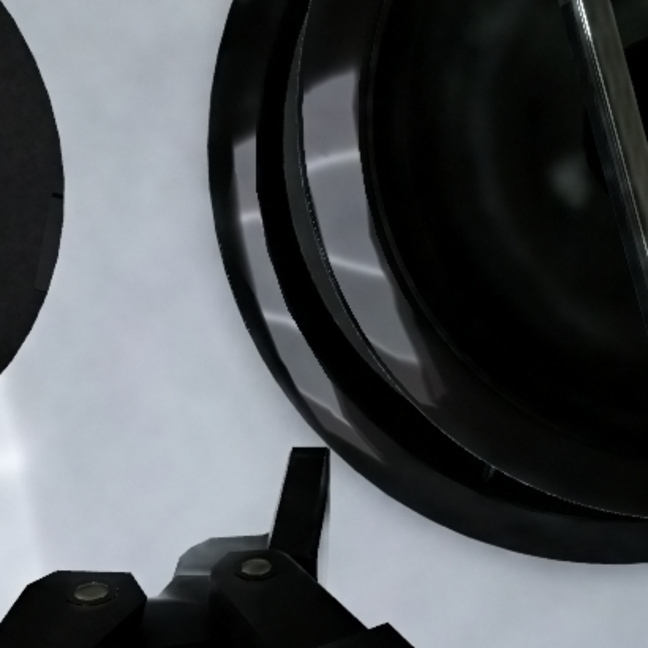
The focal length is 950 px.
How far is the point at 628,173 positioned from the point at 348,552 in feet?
0.508

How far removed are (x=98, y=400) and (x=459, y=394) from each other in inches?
4.81

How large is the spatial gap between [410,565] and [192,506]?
0.231ft

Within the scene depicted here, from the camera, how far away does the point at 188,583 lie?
0.120 metres

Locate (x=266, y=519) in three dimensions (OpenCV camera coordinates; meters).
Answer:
(-0.018, 0.061, 0.295)

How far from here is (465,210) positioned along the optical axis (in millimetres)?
243

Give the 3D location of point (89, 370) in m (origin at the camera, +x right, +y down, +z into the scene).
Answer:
(-0.071, 0.014, 0.290)

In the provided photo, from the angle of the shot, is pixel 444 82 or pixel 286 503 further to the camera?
pixel 444 82

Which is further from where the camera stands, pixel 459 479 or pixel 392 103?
pixel 459 479

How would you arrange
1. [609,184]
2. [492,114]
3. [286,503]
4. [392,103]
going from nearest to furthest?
[286,503] < [609,184] < [392,103] < [492,114]

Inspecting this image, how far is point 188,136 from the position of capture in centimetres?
28.0

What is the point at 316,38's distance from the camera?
21.3 cm

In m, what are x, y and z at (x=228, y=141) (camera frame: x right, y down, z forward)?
(-0.027, -0.053, 0.276)

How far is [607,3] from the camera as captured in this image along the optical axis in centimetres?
18.7

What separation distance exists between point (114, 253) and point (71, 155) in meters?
0.031

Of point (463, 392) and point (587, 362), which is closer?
point (463, 392)

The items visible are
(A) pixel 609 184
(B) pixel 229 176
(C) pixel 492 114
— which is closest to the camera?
(A) pixel 609 184

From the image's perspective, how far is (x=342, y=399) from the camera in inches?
11.08

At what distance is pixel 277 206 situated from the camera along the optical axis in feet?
0.939

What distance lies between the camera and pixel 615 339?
247 millimetres

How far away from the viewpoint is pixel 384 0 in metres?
0.210

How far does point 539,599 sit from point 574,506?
3.3 centimetres

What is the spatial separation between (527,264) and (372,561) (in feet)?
0.358
